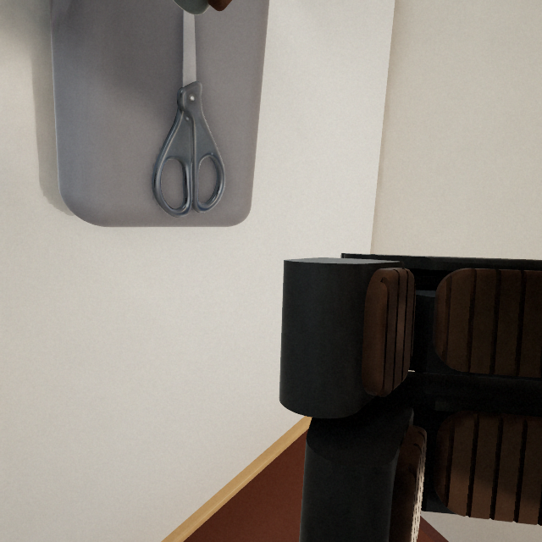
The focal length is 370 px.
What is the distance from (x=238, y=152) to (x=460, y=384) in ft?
0.876

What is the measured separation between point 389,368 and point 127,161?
243 mm

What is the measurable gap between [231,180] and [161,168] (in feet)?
0.221

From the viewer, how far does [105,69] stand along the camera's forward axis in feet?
0.718

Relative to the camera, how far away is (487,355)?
2.44 inches

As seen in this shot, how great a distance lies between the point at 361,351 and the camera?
0.048m

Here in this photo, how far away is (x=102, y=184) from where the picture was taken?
24.5 centimetres

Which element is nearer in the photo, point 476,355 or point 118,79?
point 476,355

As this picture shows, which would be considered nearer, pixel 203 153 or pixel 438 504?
pixel 438 504

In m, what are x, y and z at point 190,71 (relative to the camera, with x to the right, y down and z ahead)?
(-0.053, -0.132, 0.246)

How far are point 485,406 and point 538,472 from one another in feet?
0.041

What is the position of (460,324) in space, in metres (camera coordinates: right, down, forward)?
(0.032, 0.009, 0.062)

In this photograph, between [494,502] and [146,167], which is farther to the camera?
[146,167]

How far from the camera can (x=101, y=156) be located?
0.780ft

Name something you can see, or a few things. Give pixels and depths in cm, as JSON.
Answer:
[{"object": "scissors", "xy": [187, 138], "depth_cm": 26.3}]

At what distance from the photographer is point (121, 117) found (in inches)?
9.23

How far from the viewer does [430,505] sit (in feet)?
0.214

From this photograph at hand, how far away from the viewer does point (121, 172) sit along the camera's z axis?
249mm
